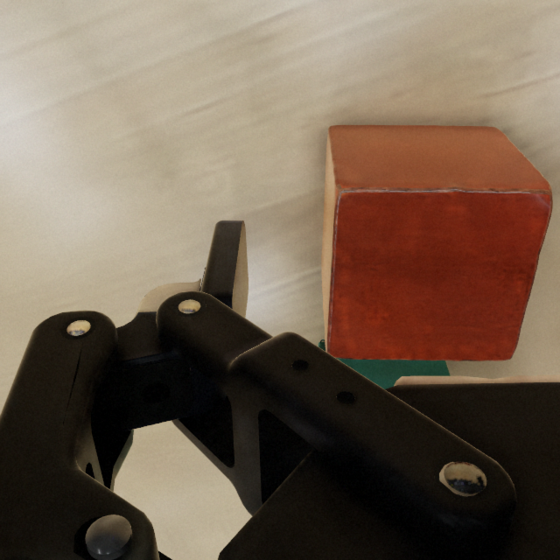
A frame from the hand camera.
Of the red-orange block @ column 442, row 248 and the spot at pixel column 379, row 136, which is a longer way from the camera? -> the spot at pixel column 379, row 136
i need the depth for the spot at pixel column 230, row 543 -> 0.072m
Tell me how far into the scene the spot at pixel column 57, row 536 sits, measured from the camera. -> 0.068m
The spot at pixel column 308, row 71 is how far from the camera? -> 0.175m
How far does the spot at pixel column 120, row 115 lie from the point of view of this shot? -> 0.183m
